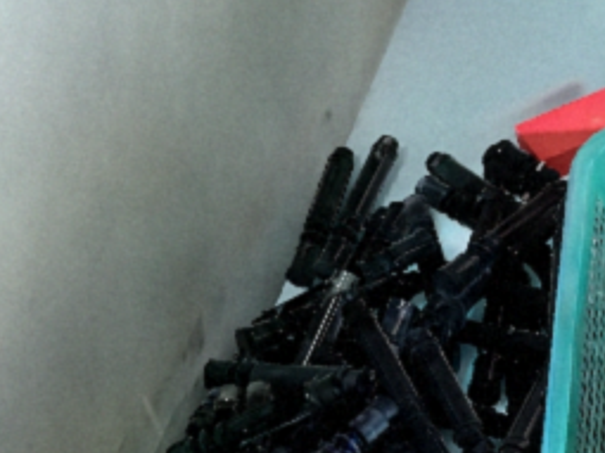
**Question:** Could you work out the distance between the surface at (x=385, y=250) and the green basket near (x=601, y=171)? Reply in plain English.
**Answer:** Straight-line distance, the surface at (x=385, y=250) to the green basket near (x=601, y=171): 19.8 centimeters.

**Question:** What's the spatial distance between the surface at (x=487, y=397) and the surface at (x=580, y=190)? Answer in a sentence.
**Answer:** Taking depth into account, the surface at (x=487, y=397) and the surface at (x=580, y=190) are 15.9 centimeters apart.

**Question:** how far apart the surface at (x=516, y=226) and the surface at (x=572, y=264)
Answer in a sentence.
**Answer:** The surface at (x=516, y=226) and the surface at (x=572, y=264) sit about 10.7 centimeters from each other.

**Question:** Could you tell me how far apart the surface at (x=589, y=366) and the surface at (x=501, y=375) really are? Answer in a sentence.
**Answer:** The real-world distance between the surface at (x=589, y=366) and the surface at (x=501, y=375) is approximately 11.4 centimeters.

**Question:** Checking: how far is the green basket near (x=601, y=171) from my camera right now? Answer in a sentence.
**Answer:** From the lens, the green basket near (x=601, y=171) is about 114.8 centimeters away.

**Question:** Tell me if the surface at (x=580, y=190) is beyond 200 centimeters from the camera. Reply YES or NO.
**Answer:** NO

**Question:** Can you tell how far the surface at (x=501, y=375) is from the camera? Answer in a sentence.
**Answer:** The estimated depth of the surface at (x=501, y=375) from the camera is 114.3 centimeters.

